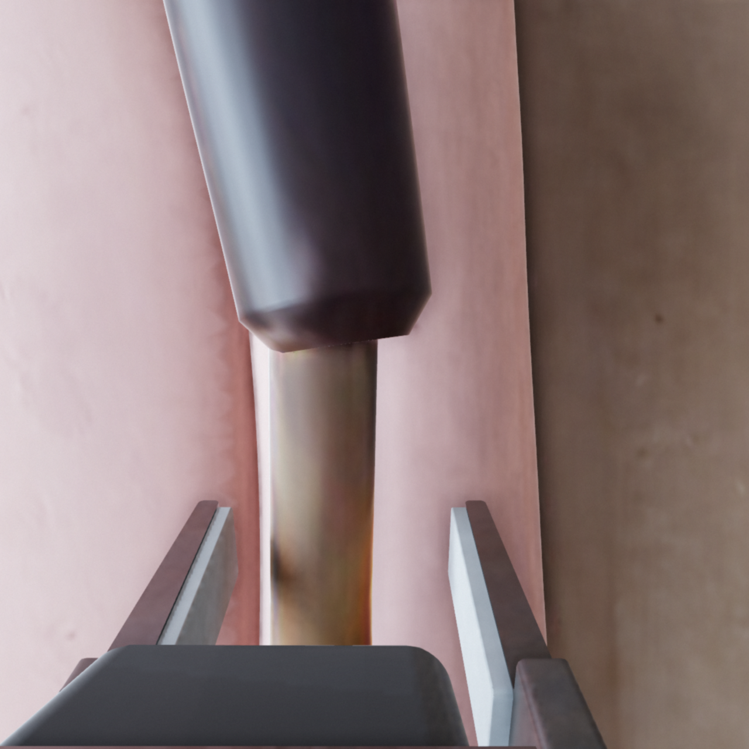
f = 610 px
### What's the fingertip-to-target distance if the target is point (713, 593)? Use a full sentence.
From the fingertips, the distance to point (713, 593) comes to 4.9 inches.

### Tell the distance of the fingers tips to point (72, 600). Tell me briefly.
Point (72, 600) sits 3.0 inches from the gripper's fingertips.

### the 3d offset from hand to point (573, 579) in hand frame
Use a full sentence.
Using the gripper's own axes, the move from the fingertips to point (573, 579) is 2.6 inches to the right, 1.6 inches down and 1.5 inches forward.

